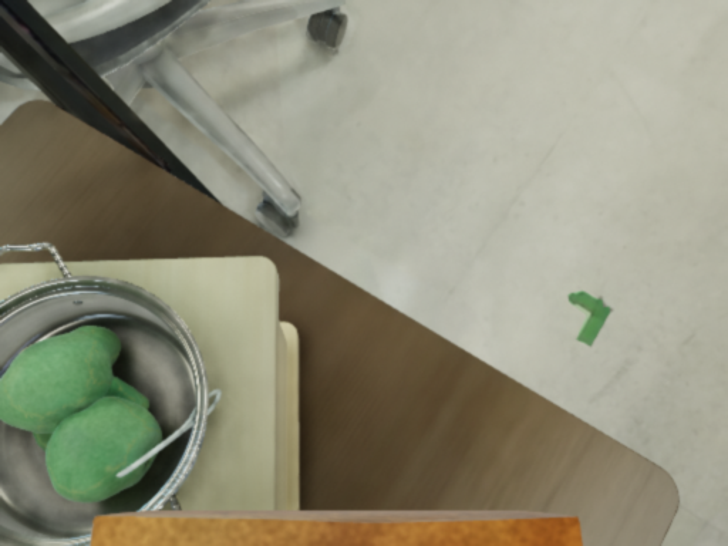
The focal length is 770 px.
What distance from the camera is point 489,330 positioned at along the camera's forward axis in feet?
3.82

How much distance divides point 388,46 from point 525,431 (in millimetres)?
1047

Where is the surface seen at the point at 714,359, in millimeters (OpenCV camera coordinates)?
(526, 129, 1152)

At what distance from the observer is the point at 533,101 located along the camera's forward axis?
1.30 meters

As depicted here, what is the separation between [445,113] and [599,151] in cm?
26.2

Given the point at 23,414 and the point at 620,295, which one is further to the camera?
the point at 620,295

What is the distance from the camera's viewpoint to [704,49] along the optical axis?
1342 mm

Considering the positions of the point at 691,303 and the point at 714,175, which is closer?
the point at 691,303

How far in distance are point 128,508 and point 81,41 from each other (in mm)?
665

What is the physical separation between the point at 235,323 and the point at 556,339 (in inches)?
36.12

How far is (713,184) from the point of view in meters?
1.25

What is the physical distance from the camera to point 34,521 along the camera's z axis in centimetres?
28.5

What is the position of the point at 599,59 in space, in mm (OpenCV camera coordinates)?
(408, -371, 1333)

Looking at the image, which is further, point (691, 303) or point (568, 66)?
point (568, 66)

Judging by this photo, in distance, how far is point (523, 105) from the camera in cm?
129.9

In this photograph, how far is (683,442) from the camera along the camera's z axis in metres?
1.11

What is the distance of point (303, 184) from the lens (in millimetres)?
1245
